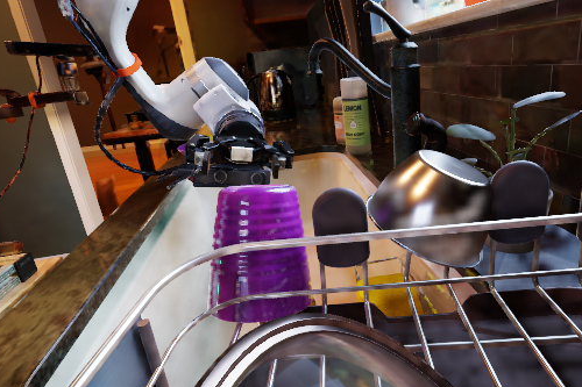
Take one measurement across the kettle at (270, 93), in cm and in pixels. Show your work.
Actual size ≈ 21.3 cm
Endpoints: (268, 69), (274, 120)
Size in the image = √((274 − 268)² + (120 − 69)²) = 51 px
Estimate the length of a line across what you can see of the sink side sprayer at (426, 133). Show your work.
Actual size ≈ 6.9 cm
Endpoints: (406, 123), (447, 144)
Size in the image = √((447 − 406)² + (144 − 123)²) = 46 px
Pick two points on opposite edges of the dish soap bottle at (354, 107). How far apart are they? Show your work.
Actual size ≈ 17.7 cm
Endpoints: (352, 77), (359, 154)
Size in the image = √((359 − 352)² + (154 − 77)²) = 77 px
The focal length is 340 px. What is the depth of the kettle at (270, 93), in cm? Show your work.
Depth = focal length × actual size / size in the image = 340 × 21.3 / 51 = 142.0 cm
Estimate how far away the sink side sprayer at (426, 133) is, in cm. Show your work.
Depth = focal length × actual size / size in the image = 340 × 6.9 / 46 = 51.0 cm
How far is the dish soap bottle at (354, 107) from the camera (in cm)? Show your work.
Depth = focal length × actual size / size in the image = 340 × 17.7 / 77 = 78.2 cm
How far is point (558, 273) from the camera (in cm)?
20.1
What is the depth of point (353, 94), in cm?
76.7
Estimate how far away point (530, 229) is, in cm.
23.0
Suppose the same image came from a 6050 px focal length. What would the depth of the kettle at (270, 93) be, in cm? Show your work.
Depth = focal length × actual size / size in the image = 6050 × 21.3 / 51 = 2526.8 cm
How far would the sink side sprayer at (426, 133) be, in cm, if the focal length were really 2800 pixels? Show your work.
Depth = focal length × actual size / size in the image = 2800 × 6.9 / 46 = 420.0 cm
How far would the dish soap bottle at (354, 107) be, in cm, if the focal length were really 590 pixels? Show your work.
Depth = focal length × actual size / size in the image = 590 × 17.7 / 77 = 135.6 cm
